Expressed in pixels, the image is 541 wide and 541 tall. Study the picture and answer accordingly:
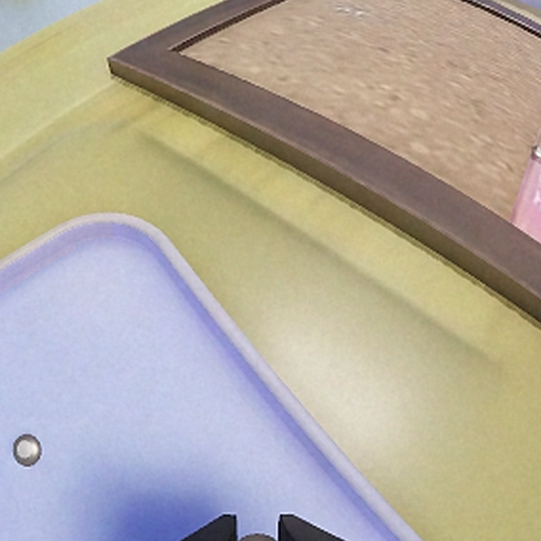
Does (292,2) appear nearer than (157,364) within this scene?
No

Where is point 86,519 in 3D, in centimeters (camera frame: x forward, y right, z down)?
(9.8, -5.2, 7.3)

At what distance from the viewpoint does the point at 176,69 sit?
19.3 cm

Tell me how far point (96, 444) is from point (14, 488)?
0.106 ft

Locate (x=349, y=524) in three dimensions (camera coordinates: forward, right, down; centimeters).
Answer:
(10.1, 2.3, 7.2)

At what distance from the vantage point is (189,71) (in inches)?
7.56

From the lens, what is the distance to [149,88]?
0.199 metres

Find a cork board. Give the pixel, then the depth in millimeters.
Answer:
[320, 40], 224 millimeters

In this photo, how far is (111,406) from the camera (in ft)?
0.382

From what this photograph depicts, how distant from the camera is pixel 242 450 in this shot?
112 mm

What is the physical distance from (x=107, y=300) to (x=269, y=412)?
66 mm

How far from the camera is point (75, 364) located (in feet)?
0.402

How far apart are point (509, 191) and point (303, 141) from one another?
9.5 centimetres

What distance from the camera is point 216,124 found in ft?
0.610

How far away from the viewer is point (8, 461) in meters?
0.103

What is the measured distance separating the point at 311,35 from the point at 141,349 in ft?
0.683

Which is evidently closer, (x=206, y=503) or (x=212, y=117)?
(x=206, y=503)

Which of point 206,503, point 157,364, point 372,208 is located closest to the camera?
point 206,503
